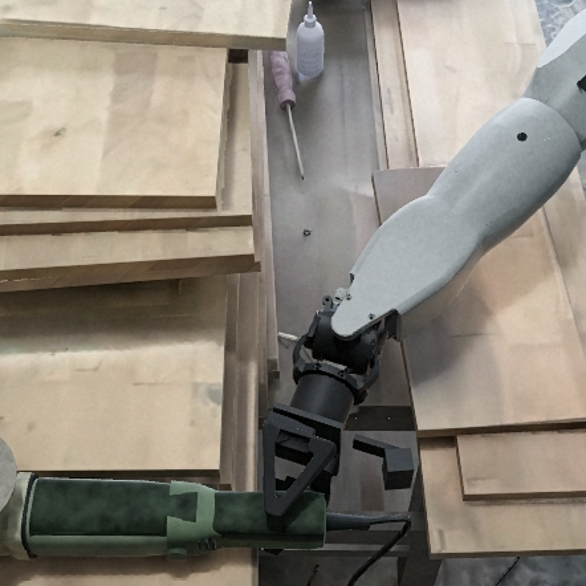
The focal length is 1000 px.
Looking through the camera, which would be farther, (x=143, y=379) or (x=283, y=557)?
(x=283, y=557)

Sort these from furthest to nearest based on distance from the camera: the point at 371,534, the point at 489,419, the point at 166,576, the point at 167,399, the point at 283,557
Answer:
the point at 283,557 > the point at 371,534 > the point at 489,419 > the point at 167,399 > the point at 166,576

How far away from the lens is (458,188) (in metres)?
1.02

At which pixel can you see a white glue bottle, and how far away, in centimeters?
(306, 57), 138.6 centimeters

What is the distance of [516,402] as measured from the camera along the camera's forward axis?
1063 mm

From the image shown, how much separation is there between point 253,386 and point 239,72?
320mm

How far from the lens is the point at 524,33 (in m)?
1.41

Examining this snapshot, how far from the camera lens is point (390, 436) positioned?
69.81 inches

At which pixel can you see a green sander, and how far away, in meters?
(139, 519), 0.871 meters

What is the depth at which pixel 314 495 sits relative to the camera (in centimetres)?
89.5

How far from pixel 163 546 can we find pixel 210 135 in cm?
37.9

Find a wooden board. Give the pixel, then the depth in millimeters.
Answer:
[237, 126], 978 millimeters

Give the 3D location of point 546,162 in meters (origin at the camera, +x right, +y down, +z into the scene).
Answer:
(0.260, -0.134, 1.026)

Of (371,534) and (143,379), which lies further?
(371,534)

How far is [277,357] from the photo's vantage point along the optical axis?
3.668 ft

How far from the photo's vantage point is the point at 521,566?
186.6 centimetres

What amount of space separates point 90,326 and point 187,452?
0.17m

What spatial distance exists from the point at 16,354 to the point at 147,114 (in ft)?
0.89

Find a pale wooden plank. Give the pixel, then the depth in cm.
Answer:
(442, 508), 103.6 cm

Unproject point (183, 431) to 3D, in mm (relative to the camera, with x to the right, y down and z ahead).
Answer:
(-103, 131, 947)

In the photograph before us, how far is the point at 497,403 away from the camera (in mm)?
1063
